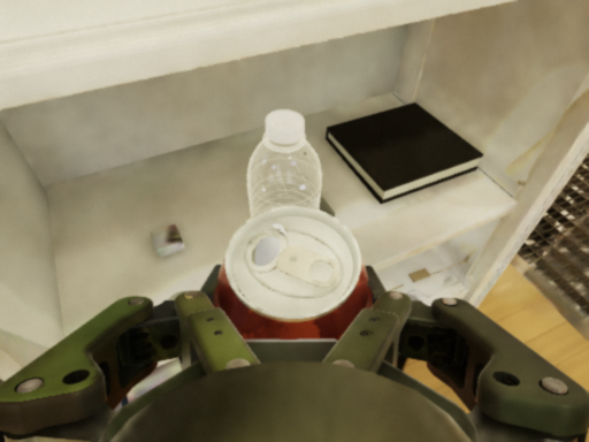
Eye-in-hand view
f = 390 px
The black notebook at x=427, y=154 appears at a camera distance of 0.520 meters.
The small whitish block at x=169, y=234 has a depth from the camera of 0.434 meters.
The black notebook at x=427, y=154 lies at a distance from the small whitish block at x=169, y=234 of about 0.344 meters.
The distance from the camera to the spot at pixel x=435, y=381 minus the distance to the spot at pixel x=38, y=144 comes out to 0.239 meters.
By my estimate, the spot at pixel x=171, y=153 is 0.555 meters from the camera.
A string stretched from the spot at pixel x=171, y=153 to the spot at pixel x=138, y=91 would measure 0.100 meters.
The camera's distance to the spot at pixel x=138, y=91 comes out to 0.479 meters.
From where the picture was taken, the spot at pixel x=394, y=114 is about 0.589 meters away.
